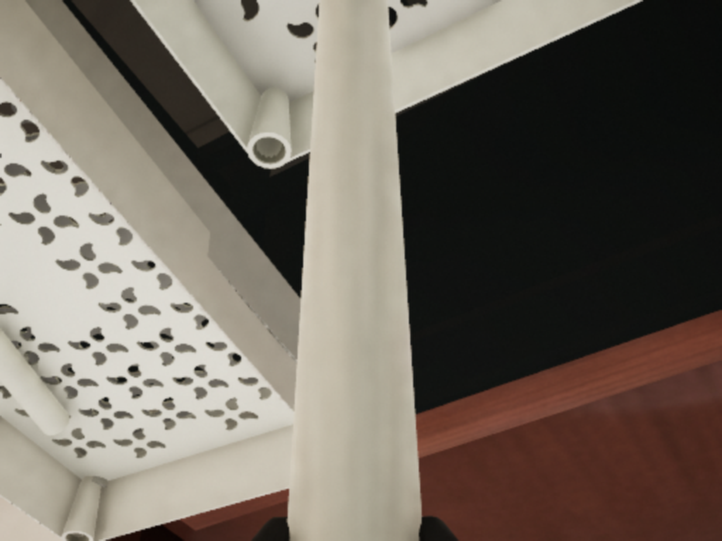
> depth from camera for the white pole at (x=371, y=392)
11.0 centimetres, roughly.
> So how far is the stacked white trays at (x=37, y=486) from the white pole at (x=371, y=392)?
~46.0 centimetres
> Checking: how far is the stacked white trays at (x=37, y=486) from my camera right now?
I'd estimate 51.1 centimetres.
> What's the range from the camera to the spot at (x=550, y=16)?
About 34.1 centimetres from the camera.
> How far off is the spot at (x=323, y=423) from the spot at (x=250, y=66)?
~30.2 centimetres
> Which is the more distant of the spot at (x=278, y=31) and the spot at (x=409, y=498)?
The spot at (x=278, y=31).
> Guess how far the spot at (x=250, y=66) is from the lens.
It's 38.4 centimetres away.
